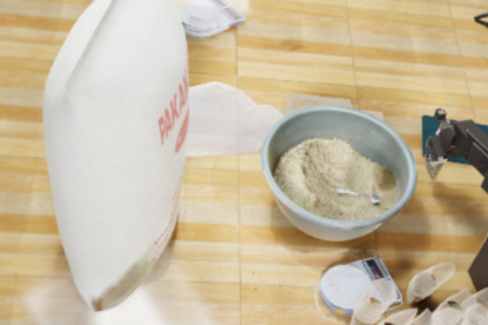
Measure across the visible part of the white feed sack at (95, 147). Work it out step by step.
Physical size ≈ 33.7 cm
Edges: (44, 147), (185, 147)
Apparent size = 185 - 44 = 141 px
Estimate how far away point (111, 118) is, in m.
1.601
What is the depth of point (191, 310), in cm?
208.4
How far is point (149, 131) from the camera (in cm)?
169.8
